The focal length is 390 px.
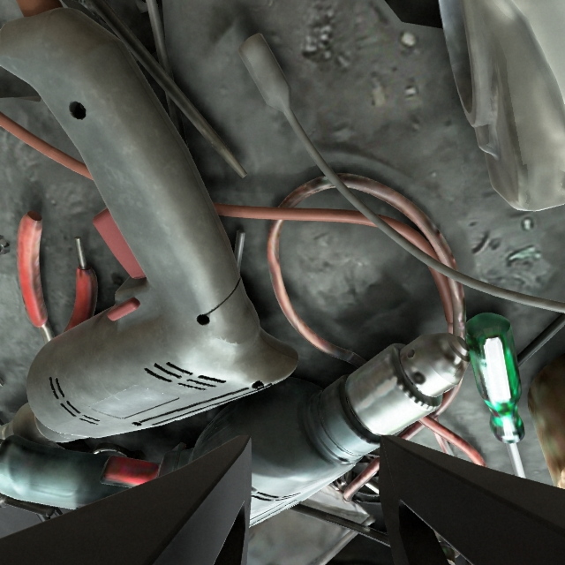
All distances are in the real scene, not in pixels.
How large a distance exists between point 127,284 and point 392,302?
14.1 cm

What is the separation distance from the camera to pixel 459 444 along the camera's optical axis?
238 mm

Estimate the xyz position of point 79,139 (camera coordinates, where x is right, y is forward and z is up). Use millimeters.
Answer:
(-76, 146, 54)

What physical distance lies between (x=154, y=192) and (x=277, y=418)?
141 millimetres

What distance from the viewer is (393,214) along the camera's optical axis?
19.5 centimetres

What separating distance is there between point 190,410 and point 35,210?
161 millimetres

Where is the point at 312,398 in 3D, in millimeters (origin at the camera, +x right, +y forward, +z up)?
(18, 235, -70)

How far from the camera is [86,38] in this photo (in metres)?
0.133

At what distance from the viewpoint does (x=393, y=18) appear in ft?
0.533

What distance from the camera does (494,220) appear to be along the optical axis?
184mm

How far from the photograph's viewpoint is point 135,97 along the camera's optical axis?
14.3cm

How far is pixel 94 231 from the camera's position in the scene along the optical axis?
246mm

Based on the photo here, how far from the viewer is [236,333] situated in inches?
7.65

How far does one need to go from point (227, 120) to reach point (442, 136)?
0.340 feet

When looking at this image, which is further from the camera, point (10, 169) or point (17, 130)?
point (10, 169)

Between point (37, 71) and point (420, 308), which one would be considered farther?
point (420, 308)

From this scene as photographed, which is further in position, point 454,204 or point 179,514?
point 454,204
